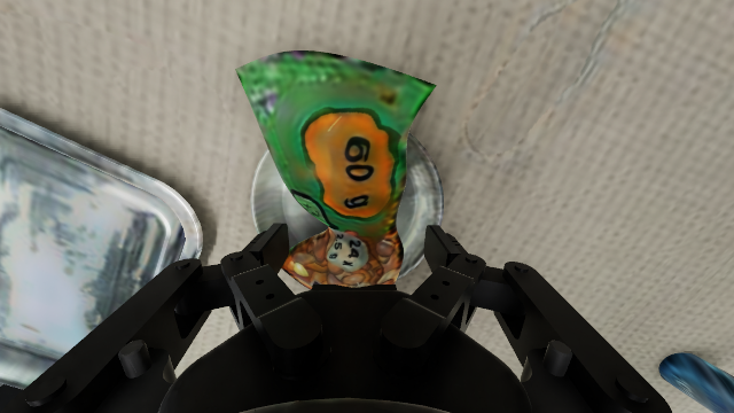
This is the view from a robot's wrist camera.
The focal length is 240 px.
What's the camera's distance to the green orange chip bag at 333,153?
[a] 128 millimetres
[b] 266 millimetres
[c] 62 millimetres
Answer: [a]
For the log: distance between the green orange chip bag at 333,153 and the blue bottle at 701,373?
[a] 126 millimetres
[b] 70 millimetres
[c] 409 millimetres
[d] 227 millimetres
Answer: [c]
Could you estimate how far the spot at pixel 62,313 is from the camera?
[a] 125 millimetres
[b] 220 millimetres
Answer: [b]
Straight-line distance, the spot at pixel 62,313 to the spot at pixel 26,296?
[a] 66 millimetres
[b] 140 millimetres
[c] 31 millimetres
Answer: [c]
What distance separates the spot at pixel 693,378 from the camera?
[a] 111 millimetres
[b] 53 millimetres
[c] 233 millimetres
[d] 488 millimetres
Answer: [c]
